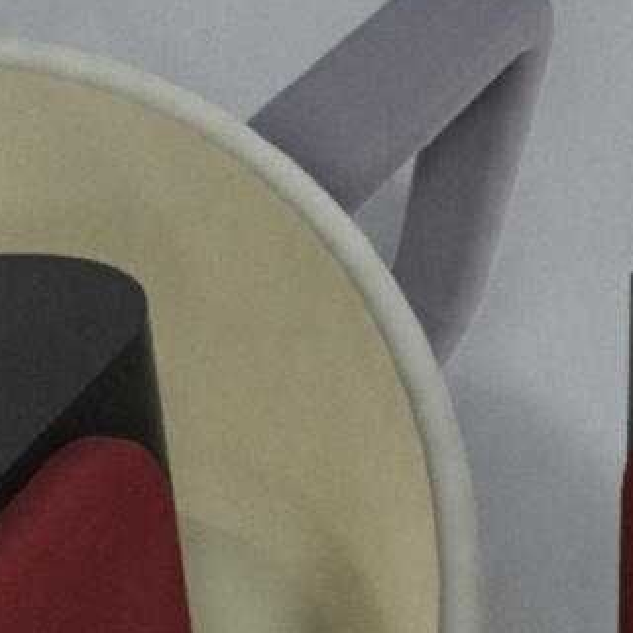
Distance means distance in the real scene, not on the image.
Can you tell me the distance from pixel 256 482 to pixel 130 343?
9.9 cm

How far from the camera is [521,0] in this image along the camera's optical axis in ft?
0.375

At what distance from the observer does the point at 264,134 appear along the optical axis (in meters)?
0.108

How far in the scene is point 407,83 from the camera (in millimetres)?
109

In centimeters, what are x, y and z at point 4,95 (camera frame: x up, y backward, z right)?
(1.9, -10.3, -2.7)

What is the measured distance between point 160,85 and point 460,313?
0.069 m

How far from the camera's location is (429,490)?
0.082m

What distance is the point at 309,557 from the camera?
0.168 metres

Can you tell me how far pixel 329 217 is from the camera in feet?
0.290

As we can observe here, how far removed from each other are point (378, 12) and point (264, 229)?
0.095 ft

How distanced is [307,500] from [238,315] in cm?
4.5

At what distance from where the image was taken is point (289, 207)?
91mm

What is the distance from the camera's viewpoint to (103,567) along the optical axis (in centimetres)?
6.3

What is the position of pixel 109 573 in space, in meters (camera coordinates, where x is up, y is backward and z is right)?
(-0.013, -0.063, -0.011)

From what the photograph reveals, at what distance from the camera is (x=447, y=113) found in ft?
0.364

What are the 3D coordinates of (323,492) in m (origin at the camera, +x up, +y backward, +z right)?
(-0.021, -0.149, 0.001)
